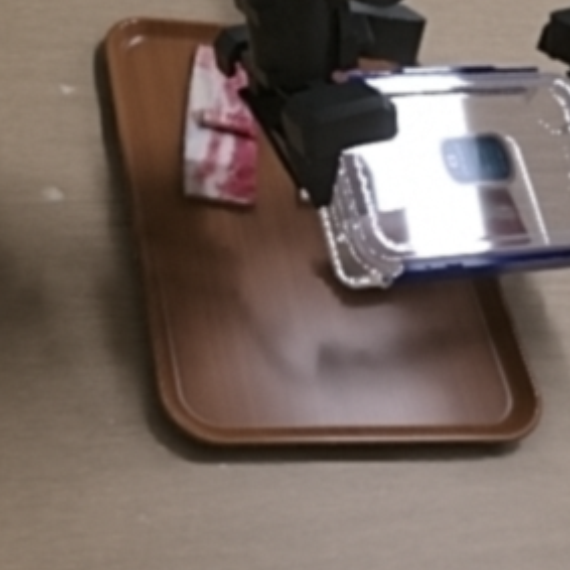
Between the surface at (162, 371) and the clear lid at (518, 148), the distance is 30 cm.
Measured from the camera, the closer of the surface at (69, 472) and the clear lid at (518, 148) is the surface at (69, 472).
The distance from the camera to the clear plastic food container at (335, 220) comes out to 93 cm.
